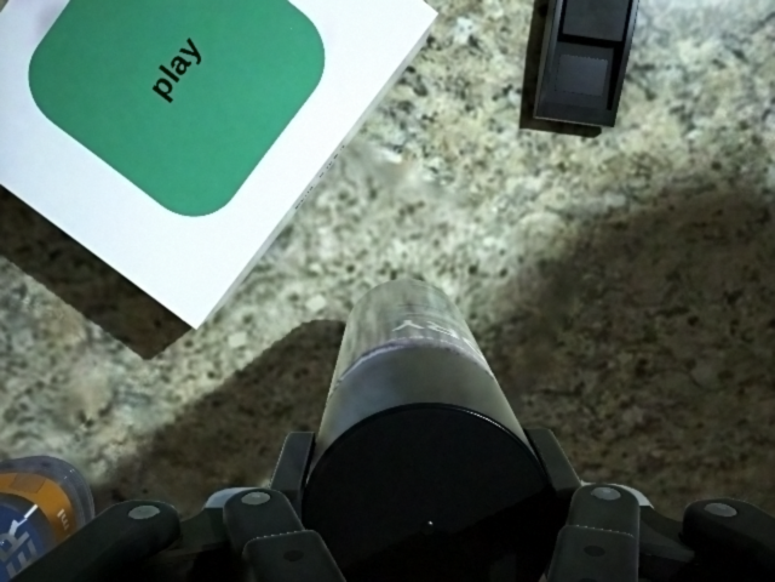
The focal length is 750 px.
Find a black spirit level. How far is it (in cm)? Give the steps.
Pixel: (590, 86)
Edge pixels: (541, 52), (627, 65)
Size in pixels = sqrt((627 - 541)^2 + (65 - 52)^2) = 87 px
Physical size: about 4.0 cm
Distance = focal length * physical size / size in pixels = 750 * 4.0 / 87 = 34.5 cm
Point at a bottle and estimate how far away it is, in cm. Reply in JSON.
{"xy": [383, 329], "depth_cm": 22.1}
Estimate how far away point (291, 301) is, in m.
0.384
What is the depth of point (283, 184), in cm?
30.7
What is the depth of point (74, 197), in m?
0.305
